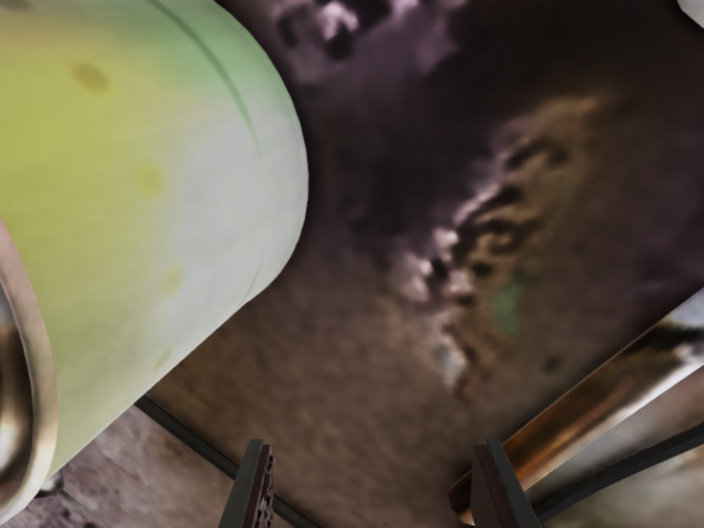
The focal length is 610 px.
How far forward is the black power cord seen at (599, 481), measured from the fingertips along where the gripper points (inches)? About 3.6 inches along the axis.
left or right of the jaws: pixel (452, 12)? Confirmed: right.
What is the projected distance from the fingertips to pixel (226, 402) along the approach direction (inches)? Pixel (226, 402) is 6.5 inches ahead.
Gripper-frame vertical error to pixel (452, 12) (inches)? You'd move 4.7 inches up.
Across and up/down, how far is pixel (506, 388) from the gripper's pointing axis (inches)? It's 2.5 inches to the right and 1.4 inches down.
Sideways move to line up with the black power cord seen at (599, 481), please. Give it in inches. Close to 4.0 inches to the right.
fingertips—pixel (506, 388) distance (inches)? Roughly 5.2 inches.
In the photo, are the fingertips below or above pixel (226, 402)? In the photo, the fingertips are below pixel (226, 402).
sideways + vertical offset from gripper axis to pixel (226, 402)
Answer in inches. To center pixel (226, 402) on the tool axis, the gripper moves 2.9 inches to the left and 2.9 inches down.
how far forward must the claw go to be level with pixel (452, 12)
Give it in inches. Around 4.1 inches to go.
